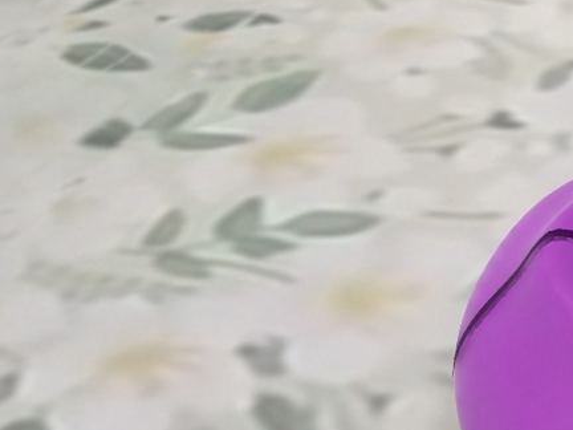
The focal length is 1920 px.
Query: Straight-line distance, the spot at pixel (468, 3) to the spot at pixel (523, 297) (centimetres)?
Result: 17.6
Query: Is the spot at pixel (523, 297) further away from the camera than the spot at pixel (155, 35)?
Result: Nope
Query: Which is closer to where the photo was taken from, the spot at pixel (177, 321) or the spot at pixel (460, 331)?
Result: spot at pixel (460, 331)
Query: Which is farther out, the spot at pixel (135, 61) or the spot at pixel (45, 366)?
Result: spot at pixel (135, 61)
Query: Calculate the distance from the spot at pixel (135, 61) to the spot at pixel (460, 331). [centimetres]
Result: 15.9
